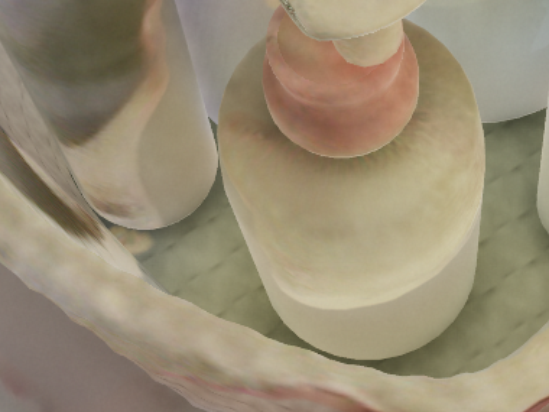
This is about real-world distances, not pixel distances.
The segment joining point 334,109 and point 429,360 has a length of 101 millimeters.
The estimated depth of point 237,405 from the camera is 312 millimeters.
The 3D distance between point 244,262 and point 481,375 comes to 95 millimeters.
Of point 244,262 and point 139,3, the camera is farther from point 244,262.
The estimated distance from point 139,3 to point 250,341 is 66 millimeters.
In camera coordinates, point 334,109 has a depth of 277 millimeters.
